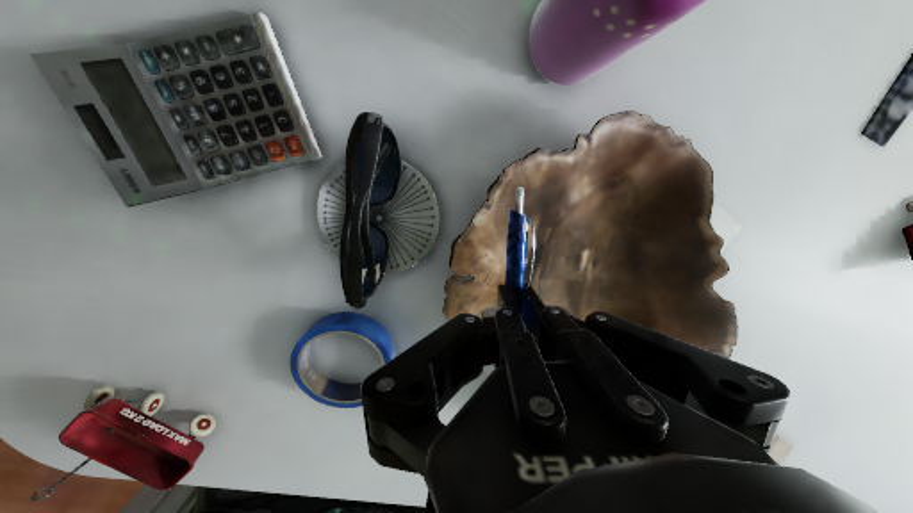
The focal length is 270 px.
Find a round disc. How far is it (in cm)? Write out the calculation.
Pixel: (414, 236)
Opposite edges: (376, 223), (438, 205)
Size in the image = √((438 − 376)² + (223 − 205)²) = 65 px
Real size ≈ 5.6 cm
Depth = focal length × real size ÷ size in the image = 270 × 5.6 ÷ 65 = 23.3 cm
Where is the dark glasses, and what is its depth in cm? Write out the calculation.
Pixel: (382, 170)
Opposite edges: (364, 306), (376, 114)
Size in the image = √((376 − 364)² + (306 − 114)²) = 192 px
Real size ≈ 14.0 cm
Depth = focal length × real size ÷ size in the image = 270 × 14.0 ÷ 192 = 19.7 cm
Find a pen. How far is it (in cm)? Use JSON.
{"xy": [518, 276], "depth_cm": 15.3}
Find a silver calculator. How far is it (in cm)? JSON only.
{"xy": [157, 141], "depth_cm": 19.2}
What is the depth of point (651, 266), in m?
0.246
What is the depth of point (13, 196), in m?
0.211
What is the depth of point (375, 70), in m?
0.208
